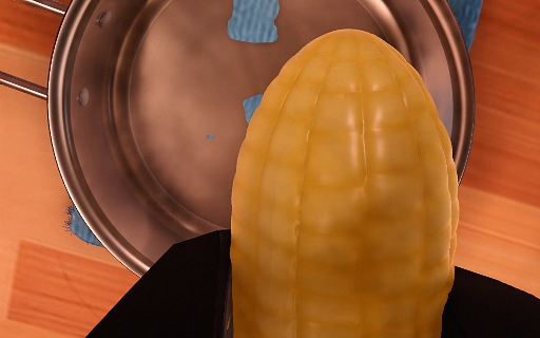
> How far into the scene is the yellow corn cob at 378,214, counting from the camera?
A. 1.4 inches
B. 0.9 inches
C. 0.6 inches
D. 2.2 inches
D
> Give an estimate of the distance between the yellow corn cob at 378,214 and the surface at 535,232.
A. 2.6 inches
B. 5.0 inches
B
> Figure out whether the surface at 168,77 or the surface at 271,107 is nearer the camera.
A. the surface at 168,77
B. the surface at 271,107
B
